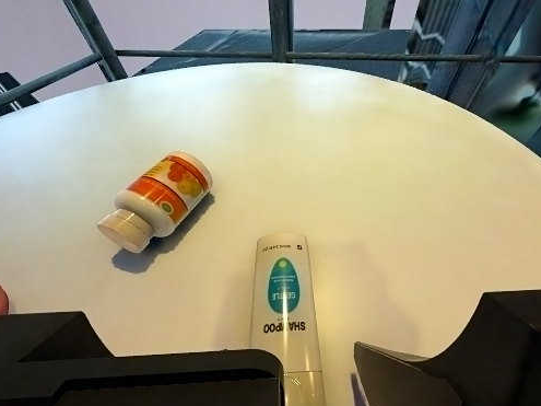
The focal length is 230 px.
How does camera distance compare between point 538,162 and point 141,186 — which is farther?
point 538,162

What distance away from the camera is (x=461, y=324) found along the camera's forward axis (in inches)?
6.20

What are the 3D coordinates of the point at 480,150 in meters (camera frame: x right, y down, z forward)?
(0.305, -0.077, 0.286)

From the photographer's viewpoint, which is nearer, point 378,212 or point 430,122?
point 378,212

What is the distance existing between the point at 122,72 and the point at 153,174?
1.41 meters

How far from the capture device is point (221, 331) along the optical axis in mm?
182

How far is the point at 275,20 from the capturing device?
0.97m

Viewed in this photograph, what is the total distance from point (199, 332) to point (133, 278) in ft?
0.27

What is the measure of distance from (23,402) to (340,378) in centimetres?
16.6

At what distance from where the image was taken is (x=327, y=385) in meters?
0.15

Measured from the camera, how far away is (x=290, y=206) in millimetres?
256

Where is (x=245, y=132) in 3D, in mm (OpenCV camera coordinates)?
(-36, -115, 373)

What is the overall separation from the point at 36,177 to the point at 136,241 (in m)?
0.24

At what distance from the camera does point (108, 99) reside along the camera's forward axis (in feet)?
1.67

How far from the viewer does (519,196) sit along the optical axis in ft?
0.74

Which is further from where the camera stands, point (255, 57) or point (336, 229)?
point (255, 57)

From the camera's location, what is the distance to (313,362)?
138 mm
